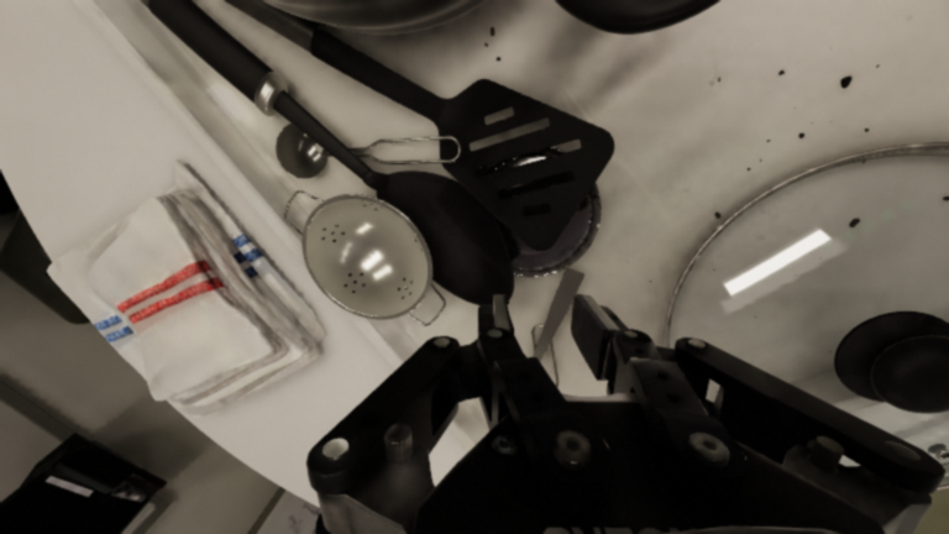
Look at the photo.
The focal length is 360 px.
How far left/right must the TCP travel to sit in line with the black slotted spatula @ [491, 99]? In cm, please.
1.9 centimeters left

How far in the gripper's pointing direction does the black cooking utensil @ [472, 239] lie beyond the fingertips? In cm, please.
11.0 centimeters

Relative to the TCP, is the black cooking utensil @ [472, 239] off to the right? Reply YES or NO.
NO

